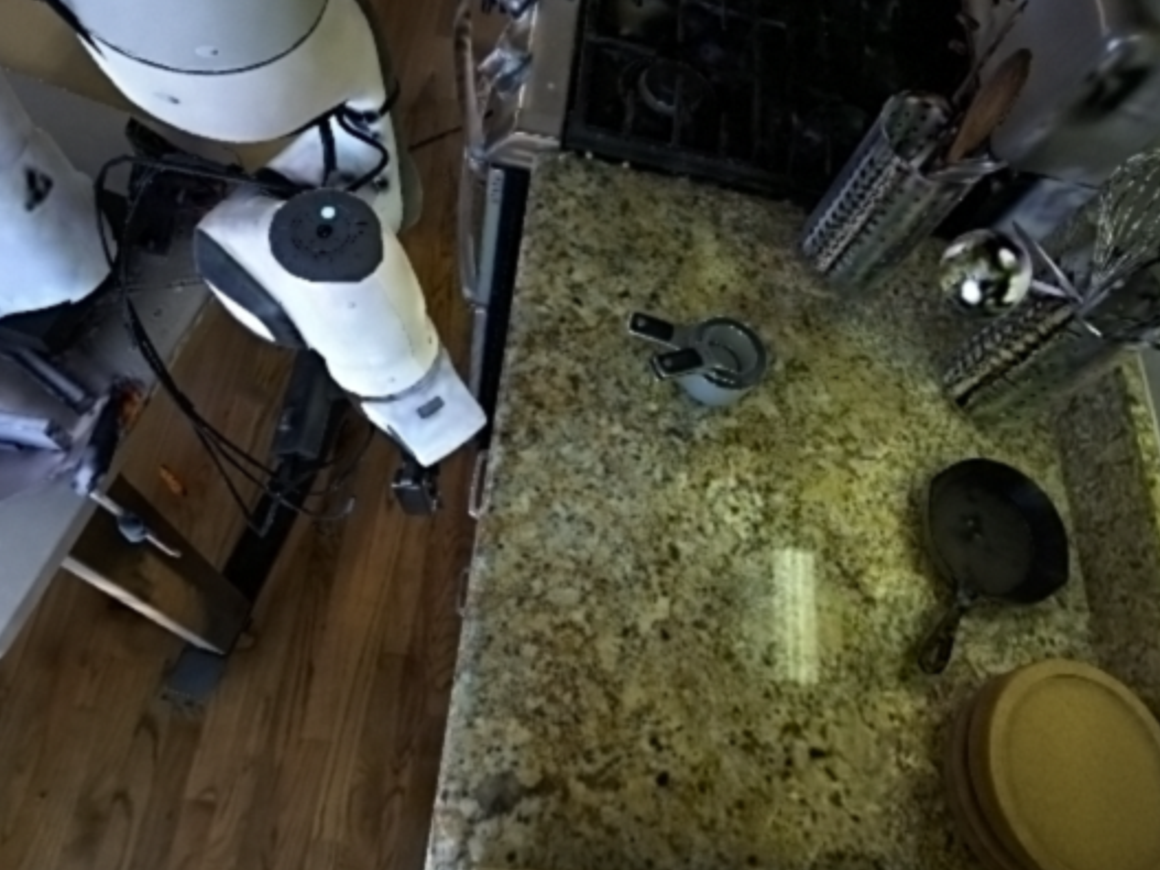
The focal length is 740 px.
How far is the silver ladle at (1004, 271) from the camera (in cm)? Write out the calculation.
Actual size: about 7.0 cm
Opposite edges: (998, 229), (1011, 310)
Size in pixels = sqrt((1011 - 998)^2 + (310 - 229)^2) = 82 px
Depth = focal length * actual size / size in pixels = 740 * 7.0 / 82 = 63.2 cm
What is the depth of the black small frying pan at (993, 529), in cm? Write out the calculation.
Actual size: about 14.0 cm
Opposite edges: (937, 566), (1069, 570)
Size in pixels = sqrt((1069 - 937)^2 + (570 - 566)^2) = 132 px
Depth = focal length * actual size / size in pixels = 740 * 14.0 / 132 = 78.5 cm
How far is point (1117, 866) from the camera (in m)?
0.605
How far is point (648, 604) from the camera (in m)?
0.685
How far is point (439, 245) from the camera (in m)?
1.876
